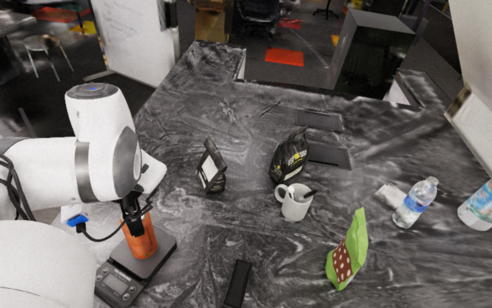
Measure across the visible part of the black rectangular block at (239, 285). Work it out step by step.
Real size ≈ 4.6 cm
Edges: (228, 282), (246, 288)
Size in pixels = sqrt((246 - 228)^2 + (288 - 282)^2) = 19 px
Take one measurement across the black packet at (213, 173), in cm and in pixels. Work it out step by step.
Real size ≈ 15.4 cm
Edges: (205, 150), (221, 192)
Size in pixels = sqrt((221 - 205)^2 + (192 - 150)^2) = 45 px
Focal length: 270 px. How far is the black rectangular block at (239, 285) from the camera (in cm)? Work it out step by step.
Depth = focal length * real size / size in pixels = 270 * 4.6 / 19 = 65.4 cm
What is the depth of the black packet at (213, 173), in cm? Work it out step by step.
Depth = focal length * real size / size in pixels = 270 * 15.4 / 45 = 92.4 cm
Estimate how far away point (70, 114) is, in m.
0.383
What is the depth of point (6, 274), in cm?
14.4
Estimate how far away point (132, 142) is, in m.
0.387
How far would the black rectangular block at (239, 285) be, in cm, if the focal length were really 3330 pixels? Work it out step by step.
Depth = focal length * real size / size in pixels = 3330 * 4.6 / 19 = 806.2 cm
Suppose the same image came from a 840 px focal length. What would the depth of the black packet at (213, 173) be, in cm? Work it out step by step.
Depth = focal length * real size / size in pixels = 840 * 15.4 / 45 = 287.5 cm
